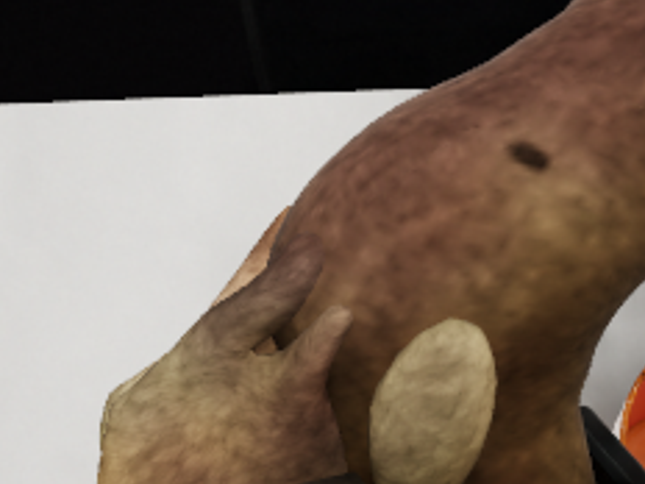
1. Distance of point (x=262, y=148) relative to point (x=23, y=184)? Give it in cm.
10.9 cm
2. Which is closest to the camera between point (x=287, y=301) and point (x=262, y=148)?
point (x=287, y=301)
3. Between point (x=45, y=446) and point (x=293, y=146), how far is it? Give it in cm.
16.4 cm
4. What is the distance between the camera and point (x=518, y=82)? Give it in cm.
12.5 cm
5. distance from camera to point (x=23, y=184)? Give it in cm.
40.3 cm
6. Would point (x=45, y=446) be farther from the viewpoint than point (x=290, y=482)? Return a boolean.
true
